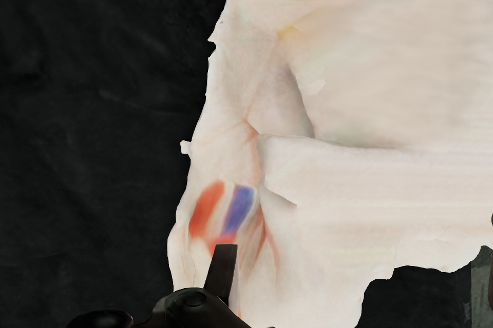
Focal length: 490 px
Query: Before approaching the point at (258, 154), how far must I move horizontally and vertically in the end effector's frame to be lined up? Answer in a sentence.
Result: Move 3.5 cm left and 2.8 cm up.
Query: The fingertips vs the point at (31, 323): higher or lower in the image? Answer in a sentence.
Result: The fingertips are higher in the image.
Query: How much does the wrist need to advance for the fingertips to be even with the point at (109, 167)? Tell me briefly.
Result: Around 11.1 cm forward.
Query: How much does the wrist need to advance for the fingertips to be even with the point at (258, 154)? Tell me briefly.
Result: Around 3.5 cm forward.
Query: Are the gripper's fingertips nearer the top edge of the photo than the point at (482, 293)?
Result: Yes.
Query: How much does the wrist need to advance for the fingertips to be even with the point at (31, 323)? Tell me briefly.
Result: Around 11.3 cm forward.
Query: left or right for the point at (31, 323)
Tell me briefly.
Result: Confirmed: left.
